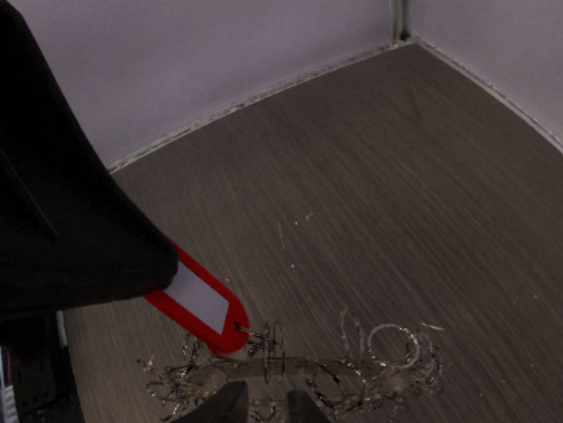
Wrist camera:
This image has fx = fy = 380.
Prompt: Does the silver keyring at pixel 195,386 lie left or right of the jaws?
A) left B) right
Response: A

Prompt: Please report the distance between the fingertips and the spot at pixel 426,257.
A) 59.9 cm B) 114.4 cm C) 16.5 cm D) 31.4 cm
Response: D

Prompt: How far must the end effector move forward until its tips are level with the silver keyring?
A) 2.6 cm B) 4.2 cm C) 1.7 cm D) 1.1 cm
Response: B

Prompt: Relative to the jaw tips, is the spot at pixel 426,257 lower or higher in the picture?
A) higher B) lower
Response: A

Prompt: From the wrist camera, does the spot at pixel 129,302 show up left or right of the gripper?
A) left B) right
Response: A

